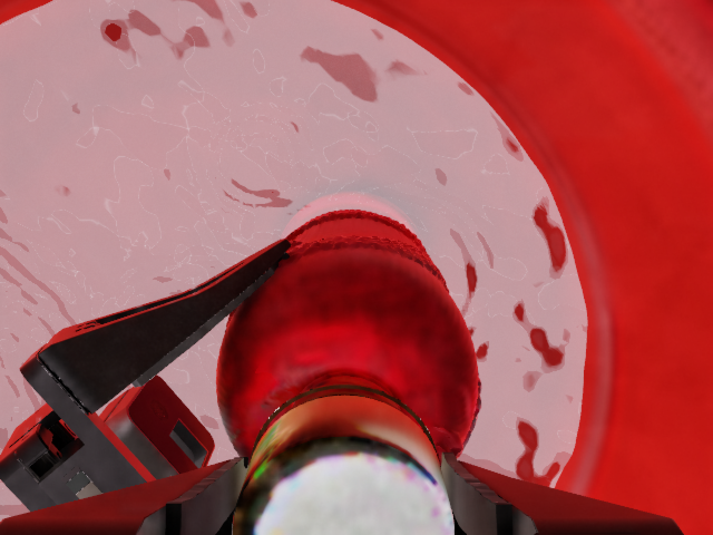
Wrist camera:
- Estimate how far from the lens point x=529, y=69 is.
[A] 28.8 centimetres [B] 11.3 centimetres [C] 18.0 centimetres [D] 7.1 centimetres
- A
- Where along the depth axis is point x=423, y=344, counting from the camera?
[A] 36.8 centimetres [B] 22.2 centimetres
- B
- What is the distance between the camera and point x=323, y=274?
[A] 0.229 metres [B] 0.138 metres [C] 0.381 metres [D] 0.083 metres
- A
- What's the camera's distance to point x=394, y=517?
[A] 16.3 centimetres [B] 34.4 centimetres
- A
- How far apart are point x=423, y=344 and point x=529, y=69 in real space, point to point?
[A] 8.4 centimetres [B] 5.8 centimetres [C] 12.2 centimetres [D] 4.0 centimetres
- C
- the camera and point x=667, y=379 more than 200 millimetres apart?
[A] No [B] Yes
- B
